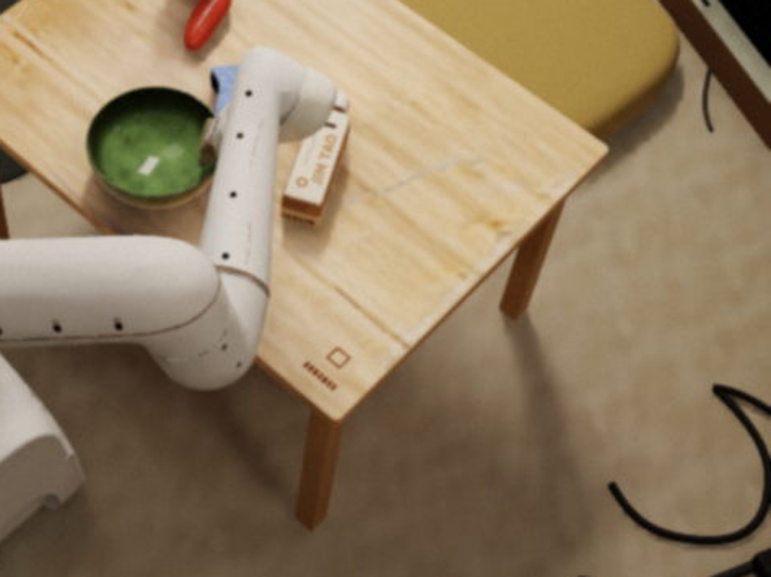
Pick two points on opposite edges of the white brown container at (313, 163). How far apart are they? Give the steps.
True span ≈ 6.0 cm
Endpoints: (296, 158), (338, 172)
Span in pixels = √((338 − 296)² + (172 − 158)²) = 44 px
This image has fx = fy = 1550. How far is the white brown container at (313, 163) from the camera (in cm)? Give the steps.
Depth = focal length × true span ÷ span in pixels = 1550 × 6.0 ÷ 44 = 211.4 cm
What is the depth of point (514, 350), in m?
2.554
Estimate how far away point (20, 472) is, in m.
2.153
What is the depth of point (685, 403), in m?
2.508
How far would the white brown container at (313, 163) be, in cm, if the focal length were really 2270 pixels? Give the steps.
Depth = focal length × true span ÷ span in pixels = 2270 × 6.0 ÷ 44 = 309.5 cm
